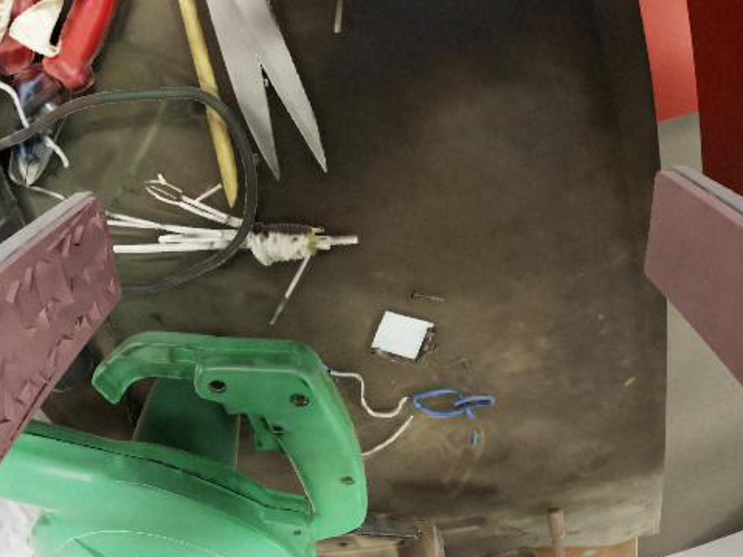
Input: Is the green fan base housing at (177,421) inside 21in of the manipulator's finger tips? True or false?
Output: true
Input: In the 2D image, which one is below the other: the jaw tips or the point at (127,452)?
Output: the point at (127,452)
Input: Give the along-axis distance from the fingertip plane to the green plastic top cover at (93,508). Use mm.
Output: 91mm
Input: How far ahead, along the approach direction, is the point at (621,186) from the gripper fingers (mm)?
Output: 223mm
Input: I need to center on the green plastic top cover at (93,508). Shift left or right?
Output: left
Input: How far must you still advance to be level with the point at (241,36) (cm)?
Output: 20.7cm
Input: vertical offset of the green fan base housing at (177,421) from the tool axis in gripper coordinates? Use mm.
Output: down: 199mm
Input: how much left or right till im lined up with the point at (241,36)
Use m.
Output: left: 0.069m
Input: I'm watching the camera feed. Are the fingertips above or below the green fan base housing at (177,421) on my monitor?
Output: above
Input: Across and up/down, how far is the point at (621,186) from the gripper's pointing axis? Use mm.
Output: right: 137mm; down: 58mm
